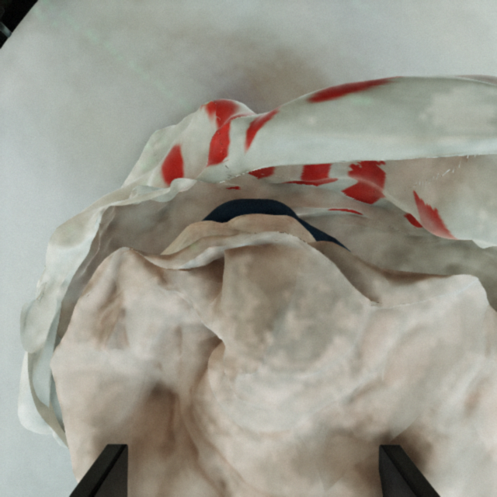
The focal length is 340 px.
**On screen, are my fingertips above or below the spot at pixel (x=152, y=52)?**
The fingertips appear below the spot at pixel (x=152, y=52) in the shot.

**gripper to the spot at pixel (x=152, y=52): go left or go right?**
I'd say left.

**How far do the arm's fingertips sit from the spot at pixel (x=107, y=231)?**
I estimate 170 millimeters.

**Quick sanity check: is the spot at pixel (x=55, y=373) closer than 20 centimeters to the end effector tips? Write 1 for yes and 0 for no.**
1

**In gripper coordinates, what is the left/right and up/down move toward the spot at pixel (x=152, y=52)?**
It's 77 millimeters left and 229 millimeters up in the gripper's frame.

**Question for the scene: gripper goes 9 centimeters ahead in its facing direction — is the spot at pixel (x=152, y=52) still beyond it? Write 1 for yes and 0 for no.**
1

